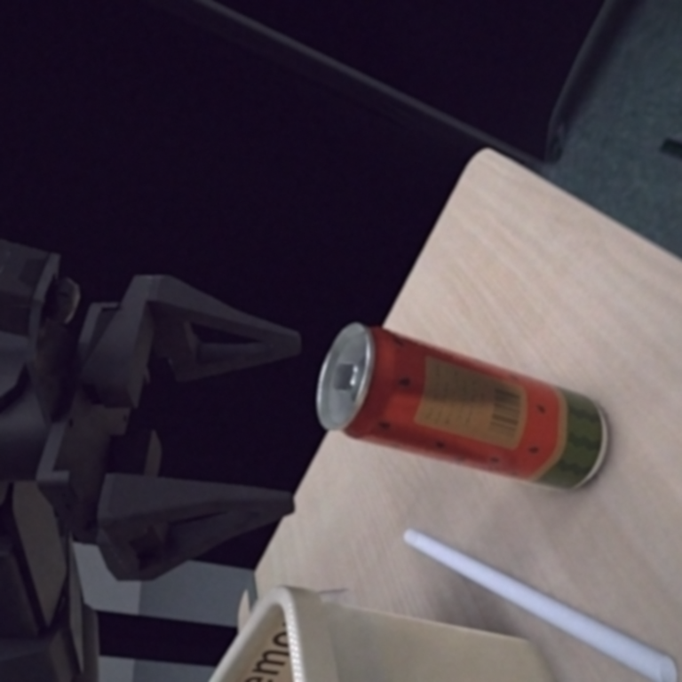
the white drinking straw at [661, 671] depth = 28.0 cm
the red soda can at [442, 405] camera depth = 29.9 cm
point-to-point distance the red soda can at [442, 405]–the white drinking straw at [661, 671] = 14.7 cm
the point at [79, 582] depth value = 53.2 cm
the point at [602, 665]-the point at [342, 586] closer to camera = the point at [602, 665]
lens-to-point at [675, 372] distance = 31.7 cm
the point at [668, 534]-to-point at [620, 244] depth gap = 8.0 cm
